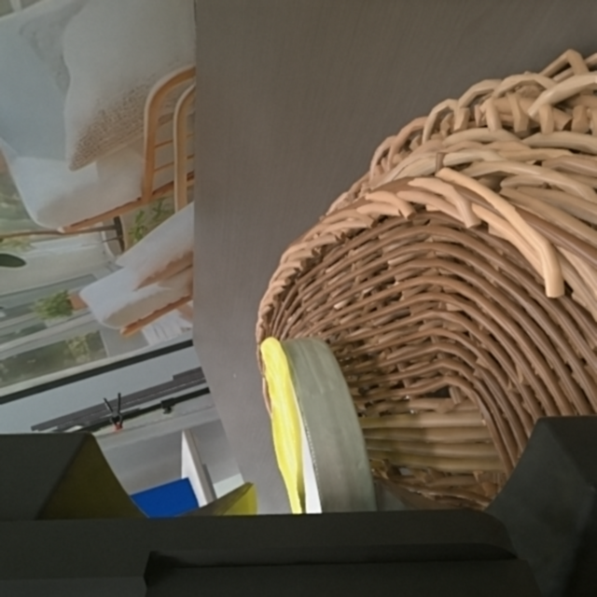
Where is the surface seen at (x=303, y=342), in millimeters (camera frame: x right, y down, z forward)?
(2, 16, 173)

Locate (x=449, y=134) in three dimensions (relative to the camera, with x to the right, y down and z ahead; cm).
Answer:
(4.6, -5.0, 14.8)

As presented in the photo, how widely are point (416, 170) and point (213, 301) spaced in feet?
2.04

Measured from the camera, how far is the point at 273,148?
385 millimetres

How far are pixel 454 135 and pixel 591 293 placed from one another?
0.230 feet

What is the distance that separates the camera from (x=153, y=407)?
4.875ft

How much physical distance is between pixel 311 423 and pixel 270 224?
0.31 meters

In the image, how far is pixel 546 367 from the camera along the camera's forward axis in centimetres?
10.5

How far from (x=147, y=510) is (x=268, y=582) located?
81.84 inches

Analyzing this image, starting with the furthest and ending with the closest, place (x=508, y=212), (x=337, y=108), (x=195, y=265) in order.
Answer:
1. (x=195, y=265)
2. (x=337, y=108)
3. (x=508, y=212)

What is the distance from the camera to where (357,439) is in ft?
0.47

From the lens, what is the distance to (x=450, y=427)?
152 mm

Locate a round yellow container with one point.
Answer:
[324, 418]

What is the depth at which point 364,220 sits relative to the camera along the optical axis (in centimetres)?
14.8

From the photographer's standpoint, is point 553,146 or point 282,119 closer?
point 553,146

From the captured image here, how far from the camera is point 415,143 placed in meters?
0.16

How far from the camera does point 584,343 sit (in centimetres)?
9.5

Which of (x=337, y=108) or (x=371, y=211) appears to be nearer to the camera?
(x=371, y=211)
